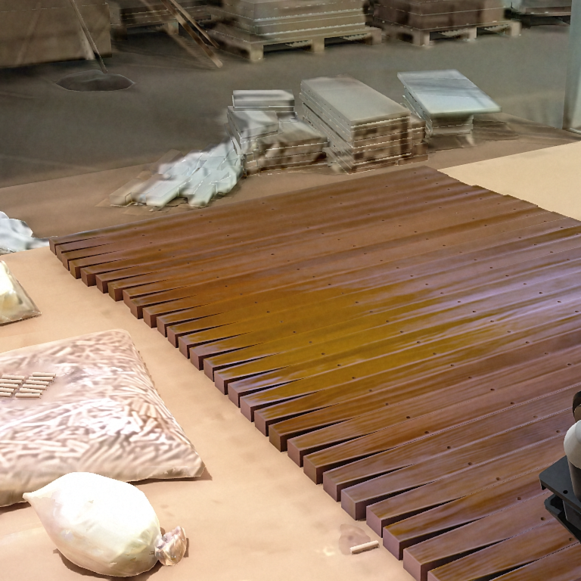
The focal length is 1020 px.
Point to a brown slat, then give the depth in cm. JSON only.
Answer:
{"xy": [284, 248], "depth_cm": 175.6}

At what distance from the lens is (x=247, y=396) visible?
127.7 centimetres

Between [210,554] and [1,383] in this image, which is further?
[1,383]

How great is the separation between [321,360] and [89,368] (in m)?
0.302

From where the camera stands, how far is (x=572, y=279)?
1.592 metres

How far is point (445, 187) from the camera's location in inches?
80.46

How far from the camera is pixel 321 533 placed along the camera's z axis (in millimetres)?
1052

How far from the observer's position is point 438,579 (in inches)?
37.24

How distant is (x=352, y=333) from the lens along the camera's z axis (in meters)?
1.435

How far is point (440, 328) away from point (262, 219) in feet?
1.843

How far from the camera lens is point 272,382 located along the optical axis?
1.310 meters

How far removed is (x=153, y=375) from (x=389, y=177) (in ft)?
2.963

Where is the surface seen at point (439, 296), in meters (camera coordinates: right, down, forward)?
(0.224, 0.010, 1.546)

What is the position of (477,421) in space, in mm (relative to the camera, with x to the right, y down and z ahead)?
(220, 154, 1205)

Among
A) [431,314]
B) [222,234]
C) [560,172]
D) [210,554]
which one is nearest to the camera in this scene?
[210,554]

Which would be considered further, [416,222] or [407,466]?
[416,222]

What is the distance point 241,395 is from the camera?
50.82 inches

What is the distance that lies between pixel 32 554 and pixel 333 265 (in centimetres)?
78.4
